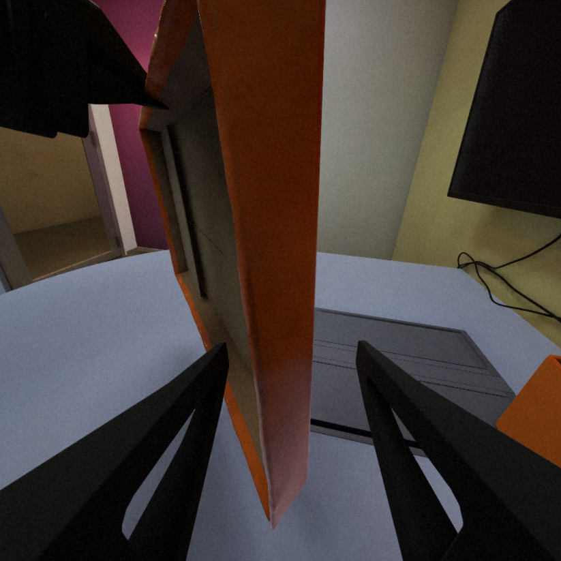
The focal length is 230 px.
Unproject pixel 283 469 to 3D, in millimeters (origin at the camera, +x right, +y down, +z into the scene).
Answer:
(3, 92, 125)

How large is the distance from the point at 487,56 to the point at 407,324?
855mm

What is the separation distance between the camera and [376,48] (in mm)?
1231

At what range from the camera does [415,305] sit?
2.108ft

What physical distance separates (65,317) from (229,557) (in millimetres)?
560

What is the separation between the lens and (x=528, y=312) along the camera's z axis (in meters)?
0.597

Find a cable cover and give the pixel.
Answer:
[373,332]

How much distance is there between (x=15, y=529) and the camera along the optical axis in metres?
0.038

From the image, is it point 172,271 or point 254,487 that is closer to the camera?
point 254,487

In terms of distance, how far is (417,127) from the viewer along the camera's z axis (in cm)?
137.5

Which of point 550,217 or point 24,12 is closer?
point 24,12

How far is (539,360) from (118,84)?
0.793 metres

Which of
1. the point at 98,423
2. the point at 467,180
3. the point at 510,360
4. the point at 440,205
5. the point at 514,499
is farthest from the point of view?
the point at 440,205

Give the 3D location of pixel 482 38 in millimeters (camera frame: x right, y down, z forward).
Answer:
(908, -1092, 841)

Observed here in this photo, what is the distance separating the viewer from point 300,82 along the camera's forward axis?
0.055 metres

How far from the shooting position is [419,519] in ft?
0.230

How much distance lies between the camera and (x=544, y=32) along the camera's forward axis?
419mm

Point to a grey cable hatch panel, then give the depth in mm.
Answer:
(491, 385), 411 mm

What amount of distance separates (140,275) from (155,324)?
28.6 cm

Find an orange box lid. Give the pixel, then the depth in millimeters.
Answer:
(220, 24), 42 millimeters
